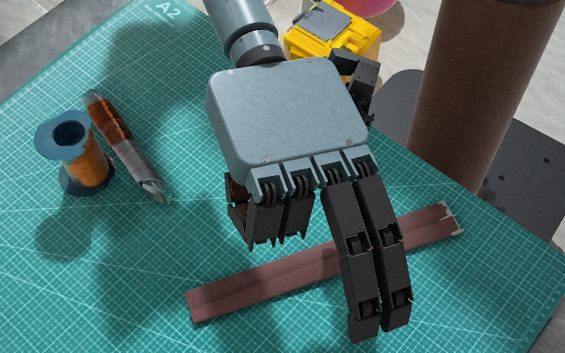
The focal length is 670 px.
Going straight from the copper wire spool at (87,158) to the copper grey cylinder at (115,130) covers 2.3 inches.
Going straight from the reddish-brown strip at (214,300) to point (543,225) covers 34.9 inches.
The distance between the lens and the copper wire spool at (87,158) is 26.1 inches.
